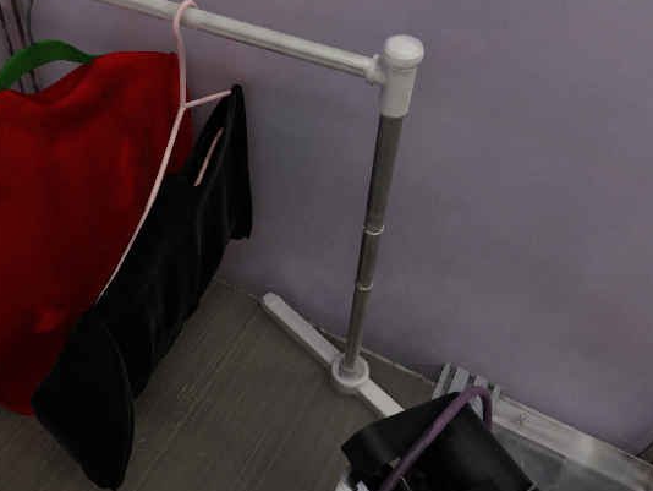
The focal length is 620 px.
Looking at this photo, what's the depth of the green clothes hanger at [54, 50]? Answer in a sentence.
The distance between the camera and the green clothes hanger at [54, 50] comes out to 60.1 cm.
Please give distance of the pink clothes hanger at [180, 49] from the spot at pixel [340, 320]. Answer in a sentence.
The 3D distance between the pink clothes hanger at [180, 49] and the spot at pixel [340, 320] comes to 58.1 cm.
Which is farther from the spot the photo was taken from, the spot at pixel [472, 304] or the clothes rack at [401, 75]? Answer in a sentence.
Of the two, the spot at pixel [472, 304] and the clothes rack at [401, 75], the farther is the spot at pixel [472, 304].
The spot at pixel [340, 320]: how much farther than the spot at pixel [146, 1]? Answer in a sentence.
The spot at pixel [340, 320] is farther from the camera than the spot at pixel [146, 1] by 49.8 cm.
Tell me the distance from the viewpoint to the spot at pixel [560, 36]. Tell me briefly.
The spot at pixel [560, 36] sits 57.2 cm from the camera.
What's the z-distance of the pink clothes hanger at [180, 49] from the camera? Answer in a sentence.
In camera coordinates, the pink clothes hanger at [180, 49] has a depth of 52.3 cm.
What is the true 3D distance from the clothes rack at [401, 75] to the green clothes hanger at [54, 50]? Answer in a sentence.
The real-world distance between the clothes rack at [401, 75] and the green clothes hanger at [54, 50] is approximately 35.7 cm.
